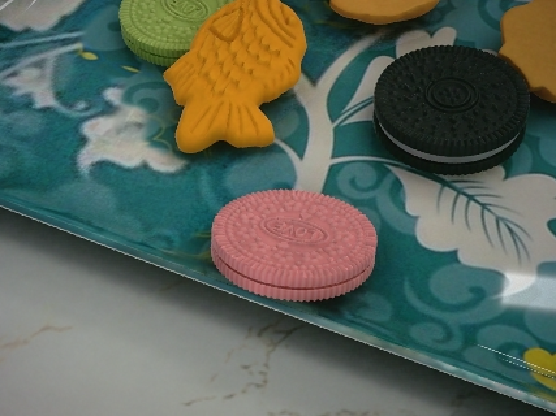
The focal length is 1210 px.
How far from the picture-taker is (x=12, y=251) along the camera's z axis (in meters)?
0.349

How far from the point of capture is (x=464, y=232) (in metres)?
0.342

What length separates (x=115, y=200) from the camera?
35.5 cm

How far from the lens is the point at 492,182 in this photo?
0.354 metres

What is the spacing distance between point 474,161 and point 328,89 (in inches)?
2.25

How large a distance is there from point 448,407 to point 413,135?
0.084 metres

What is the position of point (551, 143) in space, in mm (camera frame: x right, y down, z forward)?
(82, -19, 364)

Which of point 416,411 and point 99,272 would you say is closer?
point 416,411

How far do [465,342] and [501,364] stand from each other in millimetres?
11

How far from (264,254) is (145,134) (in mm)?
77

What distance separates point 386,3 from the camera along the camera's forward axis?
396mm

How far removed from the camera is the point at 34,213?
0.334 m

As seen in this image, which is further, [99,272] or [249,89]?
[249,89]

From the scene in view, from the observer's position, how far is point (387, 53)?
0.395m

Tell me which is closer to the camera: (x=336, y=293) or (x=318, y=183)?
(x=336, y=293)

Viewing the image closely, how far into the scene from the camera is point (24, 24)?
41.3 cm

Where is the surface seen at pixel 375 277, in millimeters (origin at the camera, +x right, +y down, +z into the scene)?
(27, 19, 331)
